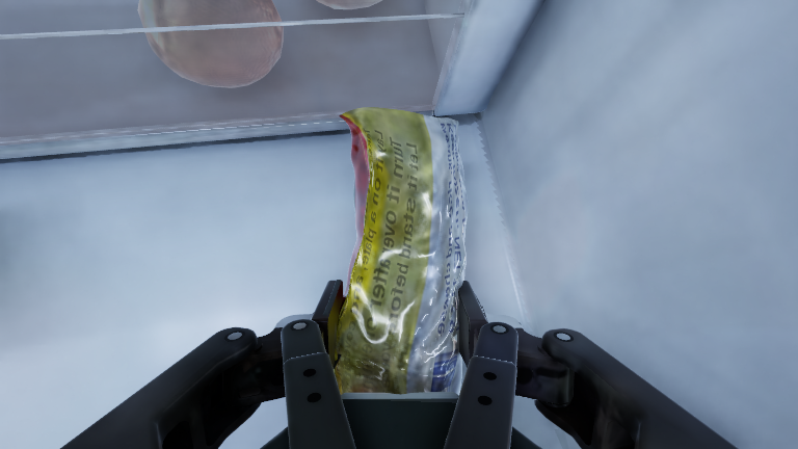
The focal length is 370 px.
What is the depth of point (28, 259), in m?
0.19
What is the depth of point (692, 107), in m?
0.10
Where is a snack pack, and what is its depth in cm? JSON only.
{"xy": [411, 262], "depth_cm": 15.5}
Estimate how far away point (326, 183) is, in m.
0.22
